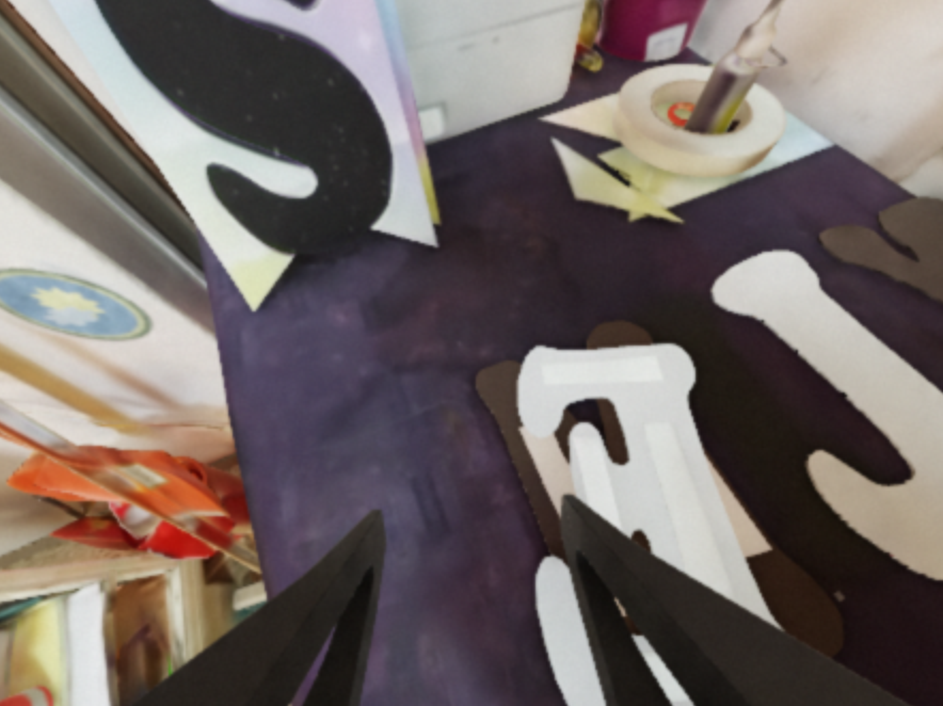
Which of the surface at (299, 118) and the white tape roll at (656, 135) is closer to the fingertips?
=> The surface at (299, 118)
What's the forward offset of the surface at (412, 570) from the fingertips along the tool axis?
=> Around 4.9 cm
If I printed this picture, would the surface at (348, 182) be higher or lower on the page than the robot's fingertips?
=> Higher
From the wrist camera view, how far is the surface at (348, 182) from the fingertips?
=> Around 22.2 cm
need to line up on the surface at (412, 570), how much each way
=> Left 2.9 cm, down 8.4 cm
